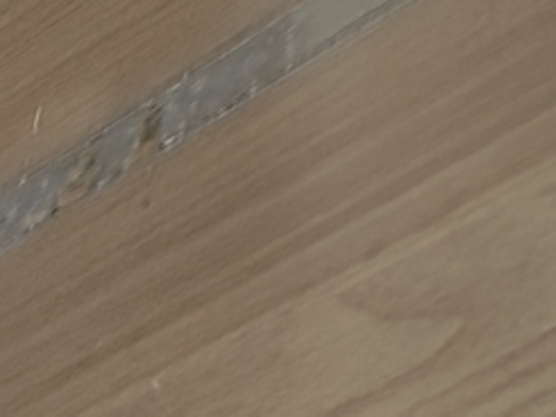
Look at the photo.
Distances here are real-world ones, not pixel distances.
Give an estimate of the distance between the spot at <82, 139> and the spot at <341, 200>.

approximately 11.1 cm

From the camera, how far is the spot at <525, 298>?

approximately 41.9 cm

The spot at <82, 139> nearer to the lens than the spot at <341, 200>? Answer yes or no.

no

What margin of depth does the spot at <94, 28> have over the spot at <550, 134>?

approximately 14.5 cm

From the camera's viewpoint, is the spot at <205, 397> closer in than the spot at <527, 338>? Answer yes or no.

no

How far apart, point to point, are the spot at <94, 28> and the spot at <525, 298>?

approximately 20.2 cm

